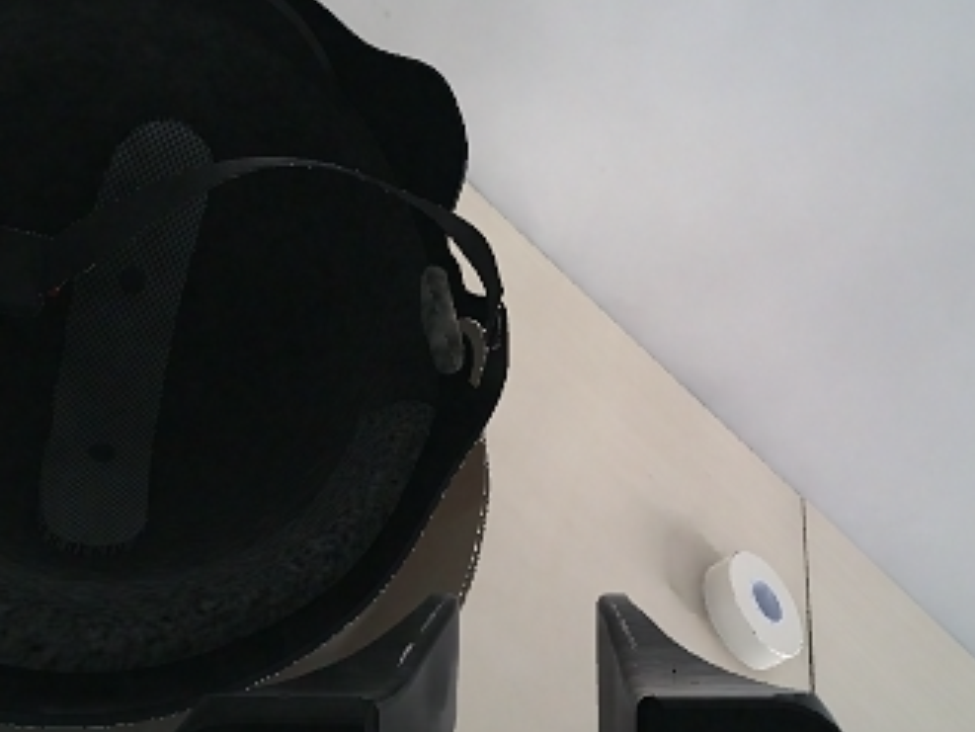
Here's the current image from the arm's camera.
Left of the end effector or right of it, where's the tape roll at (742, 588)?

Right.

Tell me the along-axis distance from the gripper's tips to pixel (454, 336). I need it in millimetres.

Approximately 103 mm.

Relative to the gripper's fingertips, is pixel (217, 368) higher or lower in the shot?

Higher.

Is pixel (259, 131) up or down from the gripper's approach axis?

Up.

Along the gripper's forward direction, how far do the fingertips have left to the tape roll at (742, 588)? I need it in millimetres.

Approximately 337 mm.

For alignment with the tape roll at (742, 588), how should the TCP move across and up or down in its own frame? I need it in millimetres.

136 mm to the right and 133 mm down.

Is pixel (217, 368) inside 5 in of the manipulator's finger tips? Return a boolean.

False

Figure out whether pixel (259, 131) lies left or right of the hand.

Left.

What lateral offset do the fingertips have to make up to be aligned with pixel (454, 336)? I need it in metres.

0.029 m to the left.

